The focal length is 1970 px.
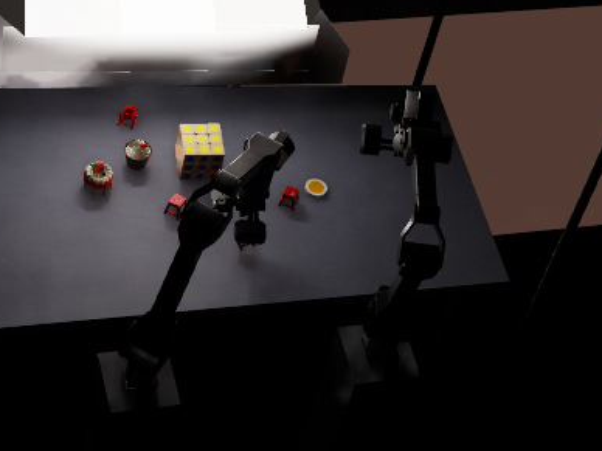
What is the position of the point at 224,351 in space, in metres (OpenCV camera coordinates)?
(-0.190, 0.311, 4.871)

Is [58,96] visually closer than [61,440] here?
Yes

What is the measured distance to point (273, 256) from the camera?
4123mm

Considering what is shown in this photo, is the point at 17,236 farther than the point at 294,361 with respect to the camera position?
No

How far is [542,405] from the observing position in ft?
16.19

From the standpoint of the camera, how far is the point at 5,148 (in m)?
4.18

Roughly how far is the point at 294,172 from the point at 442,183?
1.089 feet

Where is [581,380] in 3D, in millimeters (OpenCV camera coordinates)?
(710, 393, 5004)

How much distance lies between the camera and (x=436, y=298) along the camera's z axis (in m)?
5.09

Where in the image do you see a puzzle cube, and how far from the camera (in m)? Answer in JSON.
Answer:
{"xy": [199, 165], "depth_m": 4.174}

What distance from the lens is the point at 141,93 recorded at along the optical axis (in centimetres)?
434.1

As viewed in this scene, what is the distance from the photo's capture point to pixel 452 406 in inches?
192.34

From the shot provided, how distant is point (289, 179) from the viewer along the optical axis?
4262 mm

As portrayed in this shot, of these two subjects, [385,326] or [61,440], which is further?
[61,440]

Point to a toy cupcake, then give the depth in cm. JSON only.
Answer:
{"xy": [134, 157], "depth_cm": 416.5}

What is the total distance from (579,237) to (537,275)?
0.19 metres

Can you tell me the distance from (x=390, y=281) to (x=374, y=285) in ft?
0.12

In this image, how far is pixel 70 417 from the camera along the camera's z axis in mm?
4675

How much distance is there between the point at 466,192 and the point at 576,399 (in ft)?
2.90
